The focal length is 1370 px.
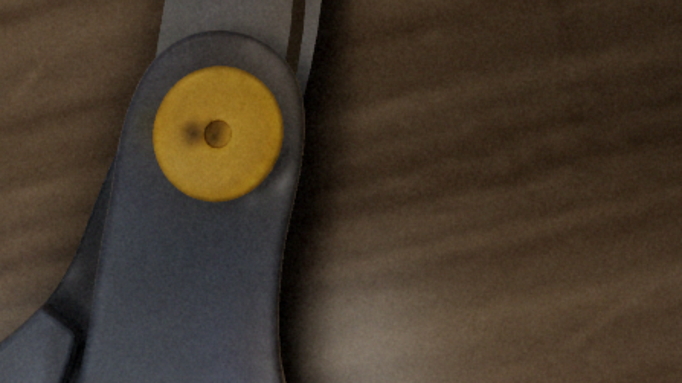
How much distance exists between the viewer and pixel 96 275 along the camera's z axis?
16.6cm

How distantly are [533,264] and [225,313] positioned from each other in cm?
4.2

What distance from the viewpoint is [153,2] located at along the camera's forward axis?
0.175 metres

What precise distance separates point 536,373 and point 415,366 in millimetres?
16

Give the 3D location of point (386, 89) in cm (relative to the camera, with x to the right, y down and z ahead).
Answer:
(0.6, -1.3, 17.7)

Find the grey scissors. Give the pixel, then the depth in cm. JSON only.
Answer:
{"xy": [186, 244], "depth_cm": 16.6}

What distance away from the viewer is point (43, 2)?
17.4cm

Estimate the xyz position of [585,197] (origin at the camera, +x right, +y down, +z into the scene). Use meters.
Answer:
(0.032, 0.001, 0.180)

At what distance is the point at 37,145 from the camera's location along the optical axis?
175 mm

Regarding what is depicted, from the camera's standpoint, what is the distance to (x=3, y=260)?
0.175 meters

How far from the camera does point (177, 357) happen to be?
0.544 feet

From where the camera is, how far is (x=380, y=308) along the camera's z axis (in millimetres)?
179

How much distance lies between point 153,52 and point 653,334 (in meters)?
0.075

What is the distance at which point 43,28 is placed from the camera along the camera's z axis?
174mm
